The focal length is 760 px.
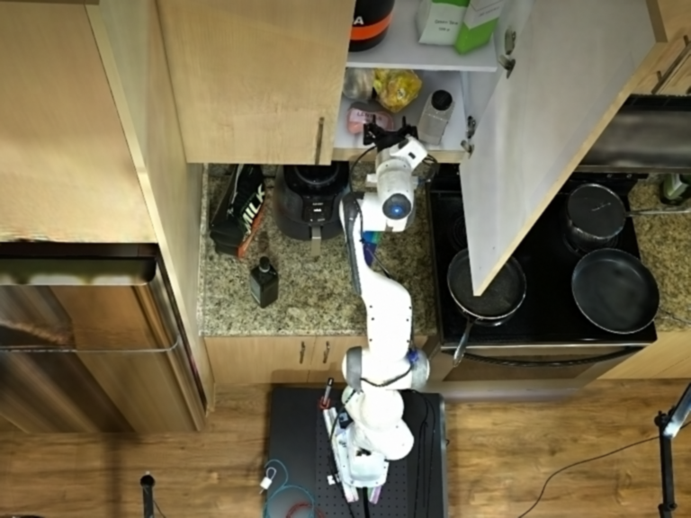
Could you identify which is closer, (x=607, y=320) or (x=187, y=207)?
(x=187, y=207)

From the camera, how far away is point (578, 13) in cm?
137.2

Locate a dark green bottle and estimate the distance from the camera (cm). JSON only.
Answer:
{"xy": [260, 281], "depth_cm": 239.9}

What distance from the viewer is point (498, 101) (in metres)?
1.838

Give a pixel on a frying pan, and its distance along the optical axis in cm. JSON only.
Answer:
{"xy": [630, 296], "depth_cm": 267.9}

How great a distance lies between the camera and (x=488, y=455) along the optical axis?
3.394m

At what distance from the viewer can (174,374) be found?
7.907ft

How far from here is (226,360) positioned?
2.967m

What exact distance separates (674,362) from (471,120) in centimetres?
176.8

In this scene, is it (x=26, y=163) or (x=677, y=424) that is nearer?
(x=26, y=163)

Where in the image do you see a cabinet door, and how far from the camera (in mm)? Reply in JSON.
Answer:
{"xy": [565, 100], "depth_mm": 1432}

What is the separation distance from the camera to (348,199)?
6.097ft

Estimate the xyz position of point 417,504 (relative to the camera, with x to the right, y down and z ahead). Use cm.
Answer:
(23.8, 80.6, 249.5)

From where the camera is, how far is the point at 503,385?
313.9 cm

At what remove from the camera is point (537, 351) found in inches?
105.74

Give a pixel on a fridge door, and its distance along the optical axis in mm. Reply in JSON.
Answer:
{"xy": [85, 403], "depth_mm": 2711}

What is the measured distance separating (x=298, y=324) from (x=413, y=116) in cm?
83.0

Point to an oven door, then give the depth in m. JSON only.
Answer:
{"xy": [518, 370], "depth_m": 2.917}

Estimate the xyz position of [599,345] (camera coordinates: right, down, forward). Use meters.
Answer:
(0.890, 0.304, 2.658)

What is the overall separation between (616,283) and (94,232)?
1.838 m

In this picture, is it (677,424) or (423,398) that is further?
(423,398)

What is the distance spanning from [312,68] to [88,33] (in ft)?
2.479
